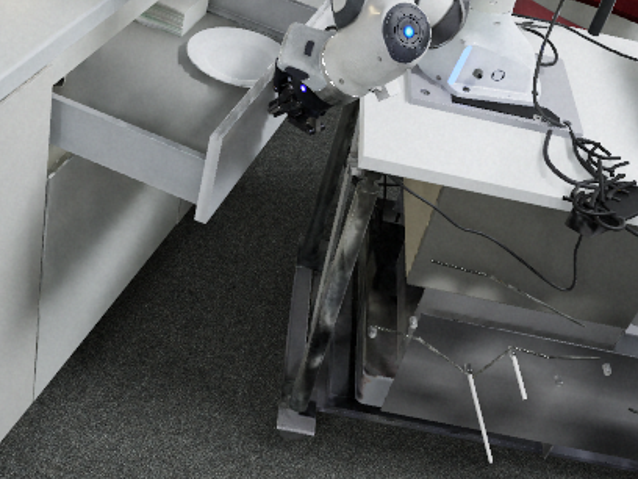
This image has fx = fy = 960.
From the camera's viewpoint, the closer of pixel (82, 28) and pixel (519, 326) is pixel (82, 28).
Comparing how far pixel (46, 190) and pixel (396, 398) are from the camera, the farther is pixel (396, 398).
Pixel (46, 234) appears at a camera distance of 1.48 m.
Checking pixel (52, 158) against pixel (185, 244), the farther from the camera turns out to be pixel (185, 244).
